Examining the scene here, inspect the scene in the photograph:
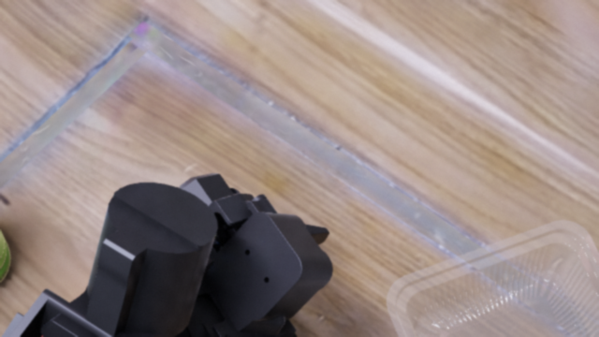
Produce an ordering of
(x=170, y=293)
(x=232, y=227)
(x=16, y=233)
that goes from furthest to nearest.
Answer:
(x=16, y=233) > (x=232, y=227) > (x=170, y=293)

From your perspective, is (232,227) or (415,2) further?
(415,2)

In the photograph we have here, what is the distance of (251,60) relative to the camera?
104.7 cm

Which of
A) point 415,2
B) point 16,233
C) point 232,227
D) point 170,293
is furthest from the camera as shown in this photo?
point 415,2

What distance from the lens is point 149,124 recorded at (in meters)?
1.025

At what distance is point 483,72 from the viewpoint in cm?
103.5

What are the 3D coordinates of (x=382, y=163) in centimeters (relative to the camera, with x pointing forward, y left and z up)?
(100.3, -5.6, 0.4)

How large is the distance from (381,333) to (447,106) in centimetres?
17.6

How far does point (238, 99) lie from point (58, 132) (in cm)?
12.7

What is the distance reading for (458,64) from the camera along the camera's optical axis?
3.409 ft

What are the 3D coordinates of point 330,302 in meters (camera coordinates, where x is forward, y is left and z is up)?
(0.955, -0.020, -0.087)

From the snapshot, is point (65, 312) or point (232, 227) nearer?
point (65, 312)

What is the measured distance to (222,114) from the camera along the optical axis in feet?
3.368

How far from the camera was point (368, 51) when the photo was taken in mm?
1047

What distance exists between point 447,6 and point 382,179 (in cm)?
15.0

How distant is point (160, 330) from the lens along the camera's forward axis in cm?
76.0

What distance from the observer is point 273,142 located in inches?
39.92

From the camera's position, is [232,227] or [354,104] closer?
[232,227]

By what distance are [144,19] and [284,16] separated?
0.334 feet

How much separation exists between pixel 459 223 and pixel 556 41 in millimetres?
161

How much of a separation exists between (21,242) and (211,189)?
0.563 ft

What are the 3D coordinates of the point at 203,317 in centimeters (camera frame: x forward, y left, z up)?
(81.3, 5.3, -8.2)

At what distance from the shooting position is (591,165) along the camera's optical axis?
3.267 ft
